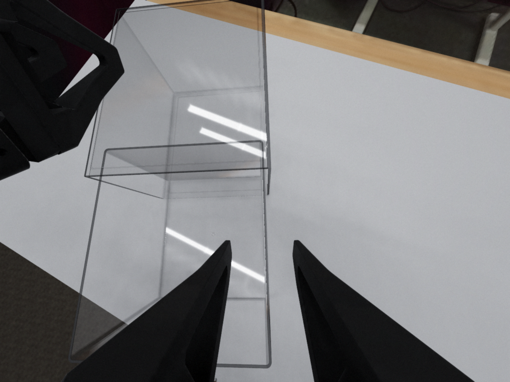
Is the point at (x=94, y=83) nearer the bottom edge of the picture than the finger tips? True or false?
False.

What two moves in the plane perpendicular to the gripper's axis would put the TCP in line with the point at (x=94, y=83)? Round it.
10 centimetres to the left, 9 centimetres up.

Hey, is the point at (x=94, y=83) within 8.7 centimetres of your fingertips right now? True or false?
False.

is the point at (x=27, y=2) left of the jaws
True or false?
True.

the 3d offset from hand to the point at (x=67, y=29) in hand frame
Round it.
10 centimetres to the left, 11 centimetres up, 3 centimetres forward.

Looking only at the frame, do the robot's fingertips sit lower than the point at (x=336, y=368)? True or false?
False.

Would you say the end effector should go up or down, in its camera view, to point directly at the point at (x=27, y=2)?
Up.

